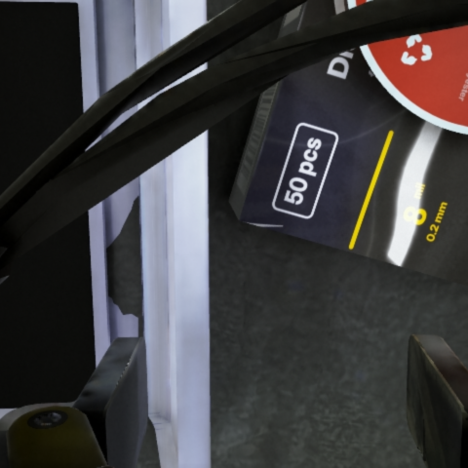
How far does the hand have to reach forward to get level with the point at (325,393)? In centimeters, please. 15.5 cm
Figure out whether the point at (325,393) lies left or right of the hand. right
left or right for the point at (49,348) left
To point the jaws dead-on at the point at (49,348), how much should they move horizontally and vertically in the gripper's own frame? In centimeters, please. left 9.6 cm; down 4.6 cm
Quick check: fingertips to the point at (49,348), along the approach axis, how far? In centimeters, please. 13.6 cm
